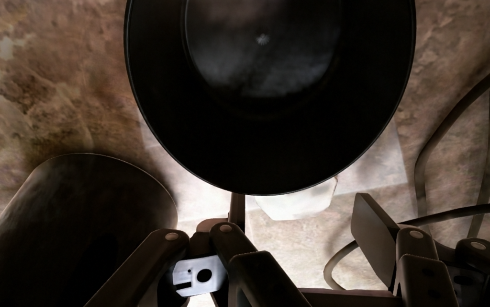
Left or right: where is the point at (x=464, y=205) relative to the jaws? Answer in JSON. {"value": "right"}
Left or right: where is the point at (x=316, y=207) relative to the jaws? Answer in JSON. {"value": "right"}
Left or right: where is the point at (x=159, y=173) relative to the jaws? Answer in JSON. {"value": "left"}
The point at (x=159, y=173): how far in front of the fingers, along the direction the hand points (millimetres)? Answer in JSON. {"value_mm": 10}
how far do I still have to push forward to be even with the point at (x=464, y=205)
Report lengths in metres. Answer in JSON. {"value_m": 0.015}
